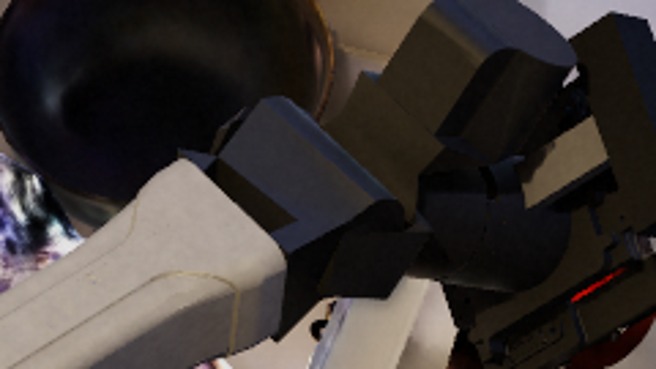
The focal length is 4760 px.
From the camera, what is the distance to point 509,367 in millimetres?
2014

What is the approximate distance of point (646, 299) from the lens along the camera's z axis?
1.98 metres

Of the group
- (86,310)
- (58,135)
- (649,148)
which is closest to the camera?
(86,310)

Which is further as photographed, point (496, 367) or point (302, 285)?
point (496, 367)

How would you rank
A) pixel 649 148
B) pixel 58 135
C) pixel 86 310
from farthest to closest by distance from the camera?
pixel 58 135 → pixel 649 148 → pixel 86 310

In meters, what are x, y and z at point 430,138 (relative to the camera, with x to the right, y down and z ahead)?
(0.040, -0.018, 1.877)

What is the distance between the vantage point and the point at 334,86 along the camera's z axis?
7.932 ft

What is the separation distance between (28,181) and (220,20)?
0.17 meters

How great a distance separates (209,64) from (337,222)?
59.0 cm

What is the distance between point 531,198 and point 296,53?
1.479ft

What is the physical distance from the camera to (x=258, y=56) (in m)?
2.41

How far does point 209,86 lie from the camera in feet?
7.92

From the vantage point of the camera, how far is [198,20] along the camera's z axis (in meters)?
2.42

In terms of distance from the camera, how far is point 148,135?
7.871 feet

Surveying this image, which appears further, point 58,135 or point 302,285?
point 58,135

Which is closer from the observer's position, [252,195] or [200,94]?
[252,195]

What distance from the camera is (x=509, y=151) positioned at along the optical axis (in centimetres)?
191.0

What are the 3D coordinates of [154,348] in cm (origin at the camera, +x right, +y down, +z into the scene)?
(-6.6, 6.3, 181.6)

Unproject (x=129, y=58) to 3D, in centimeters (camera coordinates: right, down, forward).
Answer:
(-10.1, -6.4, 242.3)

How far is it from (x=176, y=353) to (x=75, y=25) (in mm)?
603

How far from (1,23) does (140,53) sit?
0.315ft

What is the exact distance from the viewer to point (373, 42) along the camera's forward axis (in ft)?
7.92

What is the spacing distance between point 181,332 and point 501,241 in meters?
0.18
